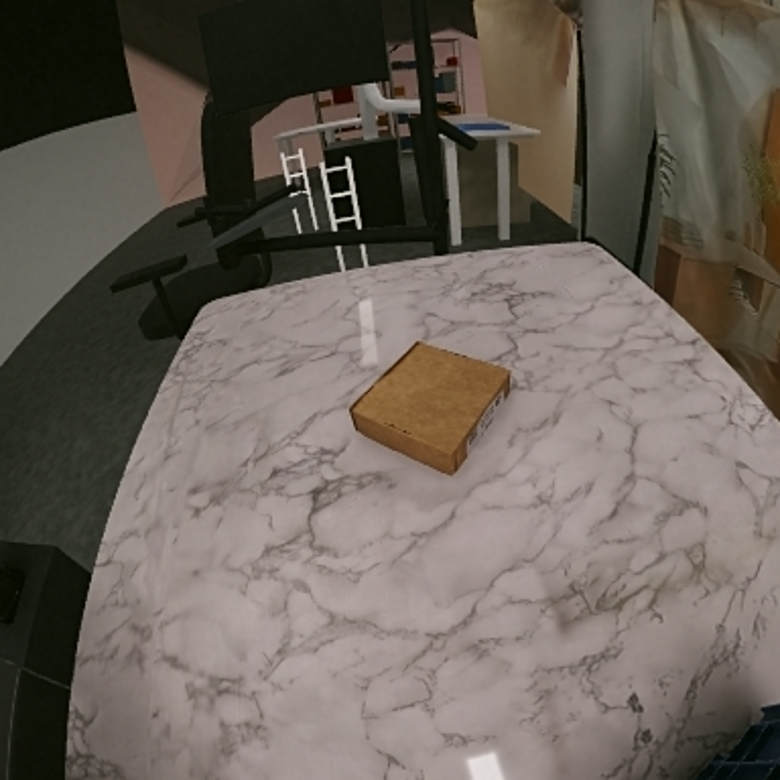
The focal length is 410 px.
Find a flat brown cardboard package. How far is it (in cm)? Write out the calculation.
Pixel: (460, 393)
Opposite edges: (382, 375), (487, 427)
Size in the image = √((487 − 382)² + (427 − 375)²) = 117 px
Real size ≈ 10.8 cm
Depth = focal length × real size ÷ size in the image = 410 × 10.8 ÷ 117 = 37.8 cm
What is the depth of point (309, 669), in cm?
21.7
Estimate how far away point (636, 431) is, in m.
0.341
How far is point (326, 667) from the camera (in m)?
0.218
